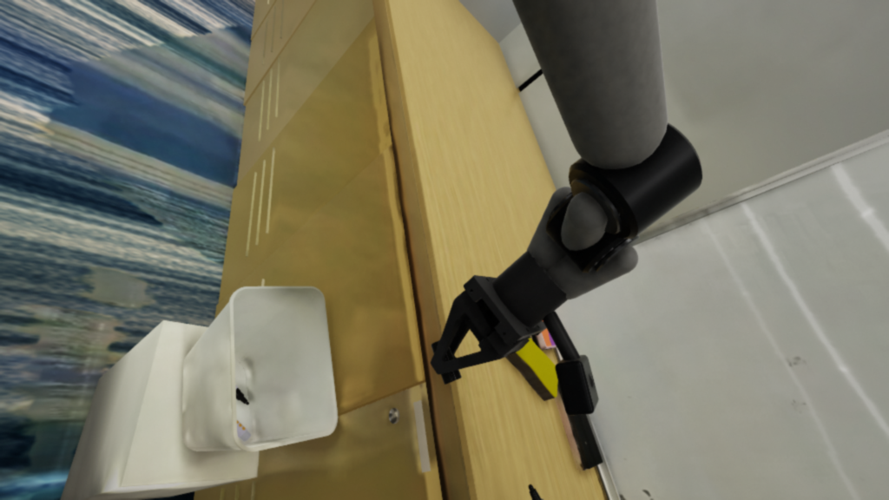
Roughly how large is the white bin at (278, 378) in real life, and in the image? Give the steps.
True span ≈ 22.9 cm
Opposite edges: (259, 286), (259, 450)
Span in the image = 450 − 286 = 164 px
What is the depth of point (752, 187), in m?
0.581
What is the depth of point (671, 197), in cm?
24.3
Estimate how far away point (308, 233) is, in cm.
83.8
